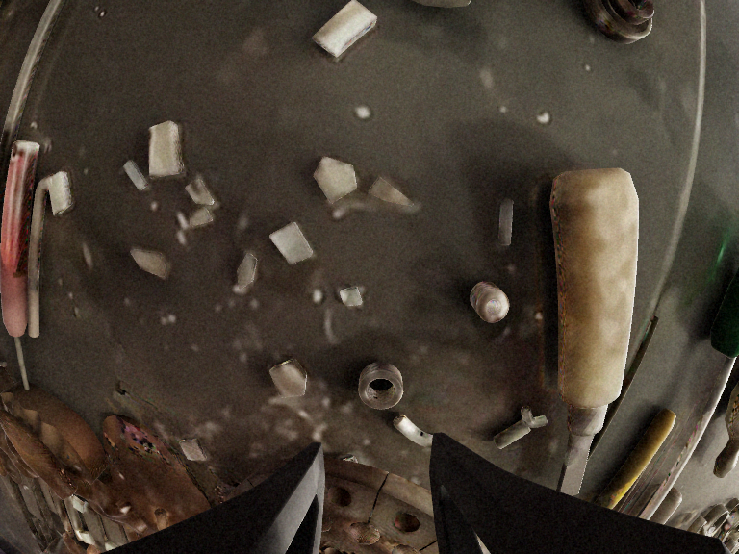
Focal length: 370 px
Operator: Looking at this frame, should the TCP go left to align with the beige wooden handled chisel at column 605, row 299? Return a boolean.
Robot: false
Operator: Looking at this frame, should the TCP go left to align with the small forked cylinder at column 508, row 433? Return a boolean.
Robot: false
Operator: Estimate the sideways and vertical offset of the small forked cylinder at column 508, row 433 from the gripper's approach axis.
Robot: right by 0.055 m and down by 0.024 m
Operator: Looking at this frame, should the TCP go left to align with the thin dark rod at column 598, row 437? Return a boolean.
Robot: false
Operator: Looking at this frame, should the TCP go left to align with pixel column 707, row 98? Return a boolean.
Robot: false
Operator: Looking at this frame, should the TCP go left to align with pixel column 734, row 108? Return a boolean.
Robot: false
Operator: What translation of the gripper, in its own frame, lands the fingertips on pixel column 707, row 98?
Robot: right by 0.160 m, up by 0.128 m and forward by 0.044 m
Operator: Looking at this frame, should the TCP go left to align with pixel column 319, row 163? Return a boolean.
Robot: true
